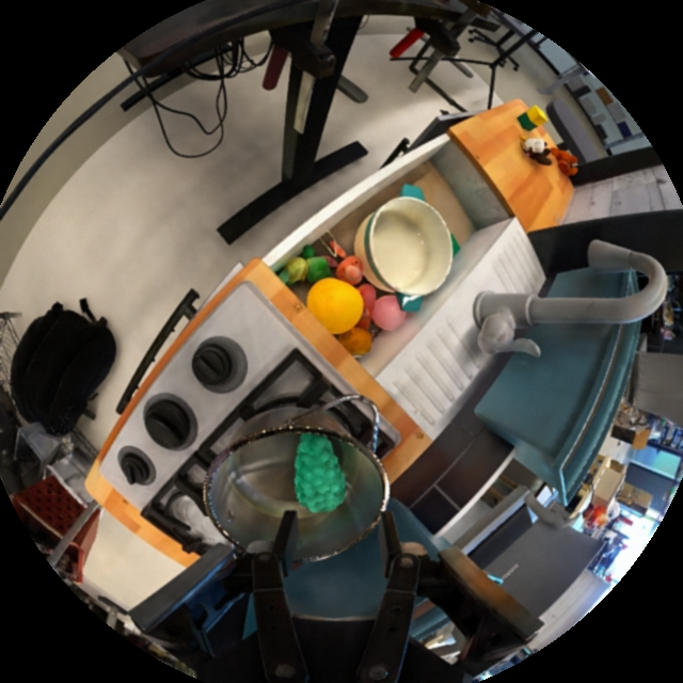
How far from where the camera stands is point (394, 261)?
1.099 ft

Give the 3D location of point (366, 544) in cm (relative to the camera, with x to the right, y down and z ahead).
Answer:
(2.3, 18.3, 17.6)

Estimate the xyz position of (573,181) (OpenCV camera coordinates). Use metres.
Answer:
(0.548, -0.376, 0.328)

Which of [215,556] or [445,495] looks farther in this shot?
[445,495]

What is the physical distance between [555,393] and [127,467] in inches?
15.45

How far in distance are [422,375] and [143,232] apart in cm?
94.1

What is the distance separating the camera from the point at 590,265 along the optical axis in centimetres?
16.6

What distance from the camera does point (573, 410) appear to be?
0.13 meters

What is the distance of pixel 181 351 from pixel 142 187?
0.91 m

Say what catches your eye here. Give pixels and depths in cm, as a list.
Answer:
- tap lever (529, 347): 17.6 cm
- pink toy fruit (391, 317): 30.0 cm
- grey faucet (538, 312): 19.0 cm
- backpack (70, 352): 48.4 cm
- stove knob (211, 369): 17.8 cm

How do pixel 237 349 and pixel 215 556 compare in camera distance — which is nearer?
pixel 215 556

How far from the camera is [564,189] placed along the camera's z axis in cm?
32.4

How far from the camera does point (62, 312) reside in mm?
502

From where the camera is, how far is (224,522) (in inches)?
5.38

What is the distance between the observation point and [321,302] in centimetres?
25.4

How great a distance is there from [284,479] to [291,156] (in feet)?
2.24

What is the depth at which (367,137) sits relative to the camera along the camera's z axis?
0.78 meters

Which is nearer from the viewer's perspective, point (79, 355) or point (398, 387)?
point (398, 387)
